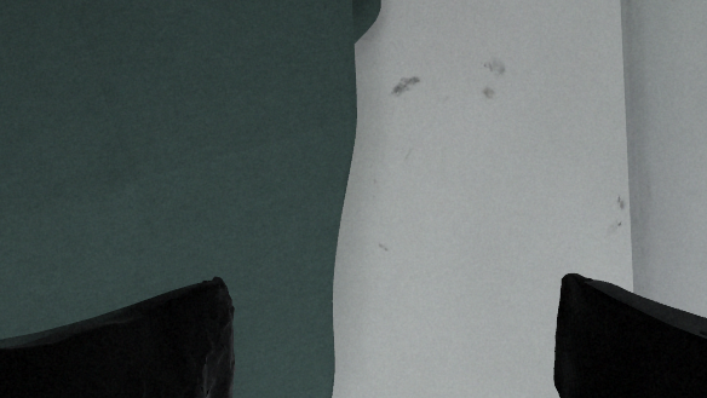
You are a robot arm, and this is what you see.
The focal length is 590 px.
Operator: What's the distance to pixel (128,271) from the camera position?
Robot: ~21.9 centimeters
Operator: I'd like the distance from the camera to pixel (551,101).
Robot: ~37.8 centimeters
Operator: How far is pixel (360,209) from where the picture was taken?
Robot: ~31.0 centimeters
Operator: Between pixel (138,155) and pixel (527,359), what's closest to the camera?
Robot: Pixel (138,155)
